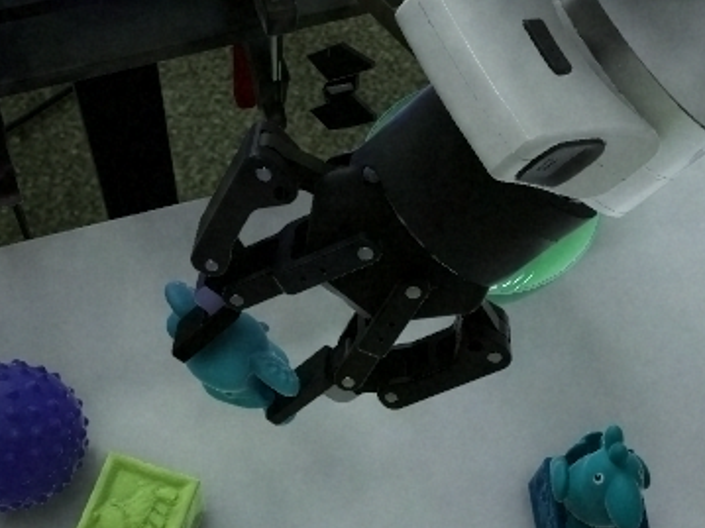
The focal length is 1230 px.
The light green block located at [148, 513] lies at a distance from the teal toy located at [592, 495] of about 243 millimeters.
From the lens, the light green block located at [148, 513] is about 680 millimeters away.
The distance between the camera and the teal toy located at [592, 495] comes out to 655 millimeters.
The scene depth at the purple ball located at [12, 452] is 668 millimeters.
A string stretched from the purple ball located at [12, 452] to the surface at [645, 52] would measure 432 millimeters.
